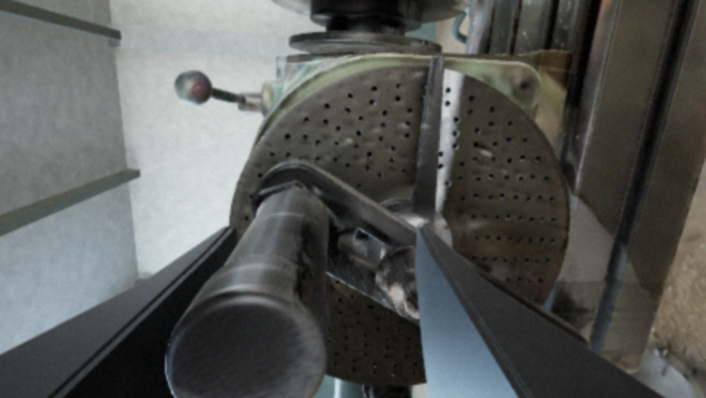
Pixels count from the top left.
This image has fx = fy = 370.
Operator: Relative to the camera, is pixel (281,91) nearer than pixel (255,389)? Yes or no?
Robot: no
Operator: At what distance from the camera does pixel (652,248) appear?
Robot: Pixel (652,248) sits about 9.1 inches away.
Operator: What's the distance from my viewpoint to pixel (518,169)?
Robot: Pixel (518,169) sits about 6.1 inches away.
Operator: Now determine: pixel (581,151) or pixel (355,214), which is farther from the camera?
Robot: The farther one is pixel (581,151).
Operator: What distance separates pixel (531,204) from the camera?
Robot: Pixel (531,204) sits about 6.3 inches away.
